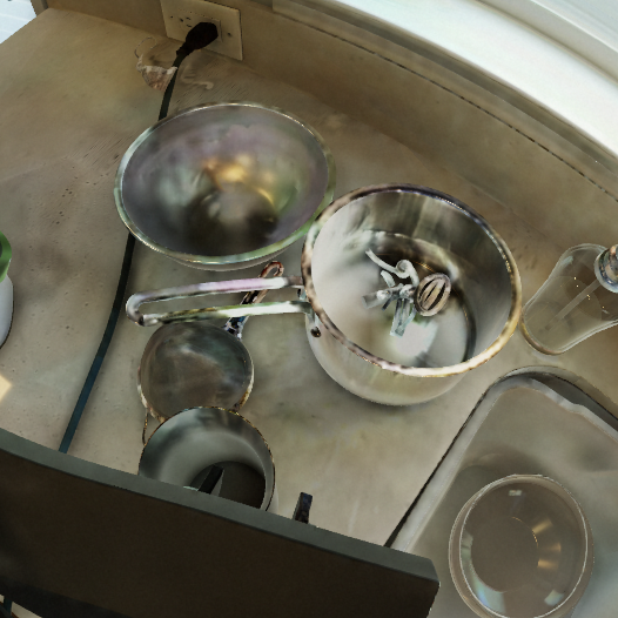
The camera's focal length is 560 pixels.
Q: Is the spot at (609, 354) or the spot at (155, 492) the nearer one?
A. the spot at (609, 354)
B. the spot at (155, 492)
A: B
Q: How far does the camera sit from the steel bowl seen at (232, 209)?
A. 1.15 m
B. 0.57 m
C. 4.75 m
D. 2.34 m
A: B
Q: Kindly provide the distance between the steel bowl seen at (232, 209) and the spot at (35, 459).
A. 0.47 m
B. 0.32 m
C. 0.14 m
D. 0.21 m
A: A
Q: From the camera's point of view, is the spot at (35, 459) or the spot at (29, 280) farther away?
A. the spot at (29, 280)
B. the spot at (35, 459)
A: A
Q: Is the spot at (25, 162) nearer the camera than the spot at (579, 375), or is it the reverse?
A. the spot at (25, 162)
B. the spot at (579, 375)
A: B
Q: Depth to the spot at (126, 55), please.
A. 2.25 m
B. 0.69 m
C. 4.05 m
D. 1.25 m
A: B
Q: What's the distance between the spot at (126, 55) and the spot at (25, 162)?
A. 0.10 m
B. 0.21 m
A: B
Q: How far off is the spot at (609, 354) from the spot at (155, 492)?
A. 0.54 m
B. 1.76 m
C. 0.97 m
A: A
